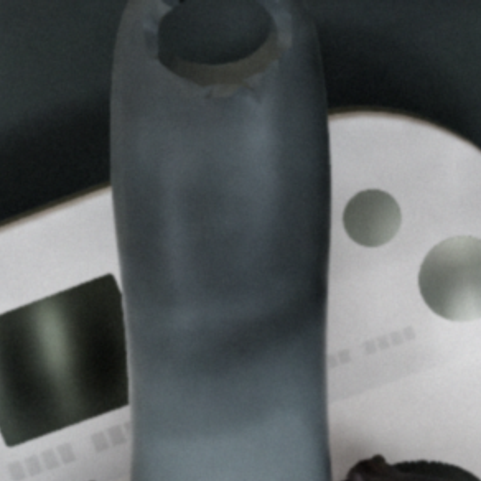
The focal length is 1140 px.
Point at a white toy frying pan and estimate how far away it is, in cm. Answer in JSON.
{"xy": [261, 272], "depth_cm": 11.2}
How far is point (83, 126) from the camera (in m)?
0.192
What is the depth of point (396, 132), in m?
0.169
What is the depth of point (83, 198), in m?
0.175
